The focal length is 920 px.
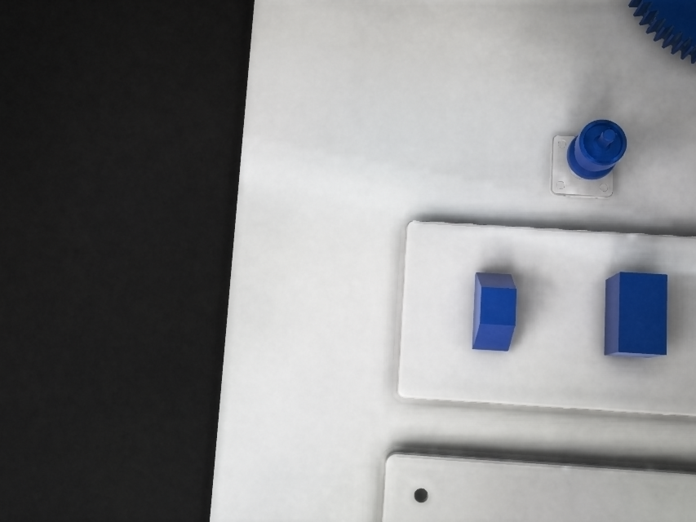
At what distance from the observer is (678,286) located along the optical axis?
25.3cm

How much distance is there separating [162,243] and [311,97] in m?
0.063

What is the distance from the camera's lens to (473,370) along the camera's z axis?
0.252 m

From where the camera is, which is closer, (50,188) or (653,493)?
(653,493)

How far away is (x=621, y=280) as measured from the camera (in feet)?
0.782

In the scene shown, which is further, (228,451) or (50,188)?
(50,188)

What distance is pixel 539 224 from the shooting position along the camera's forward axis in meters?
0.266

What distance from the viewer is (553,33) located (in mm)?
274

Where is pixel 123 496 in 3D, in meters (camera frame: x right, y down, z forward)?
(-0.065, 0.068, 0.266)

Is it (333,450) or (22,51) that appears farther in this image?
(22,51)

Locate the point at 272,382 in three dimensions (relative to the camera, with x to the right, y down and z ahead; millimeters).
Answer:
(-21, 35, 262)

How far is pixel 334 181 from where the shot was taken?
0.270 m

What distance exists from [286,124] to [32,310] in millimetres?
95

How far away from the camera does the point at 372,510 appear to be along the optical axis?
0.838 ft

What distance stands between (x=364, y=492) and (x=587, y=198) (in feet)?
0.348

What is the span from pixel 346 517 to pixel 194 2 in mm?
164

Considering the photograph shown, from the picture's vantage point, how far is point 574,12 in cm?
27.5
